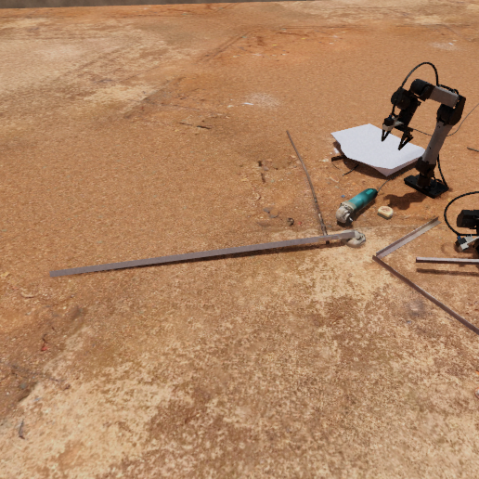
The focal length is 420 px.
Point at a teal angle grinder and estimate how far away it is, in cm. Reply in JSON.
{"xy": [354, 204], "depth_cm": 189.6}
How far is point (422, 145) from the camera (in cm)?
249.1
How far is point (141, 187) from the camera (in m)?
2.129
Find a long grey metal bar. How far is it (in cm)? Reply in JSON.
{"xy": [220, 252], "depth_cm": 171.4}
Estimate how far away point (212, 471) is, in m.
1.107
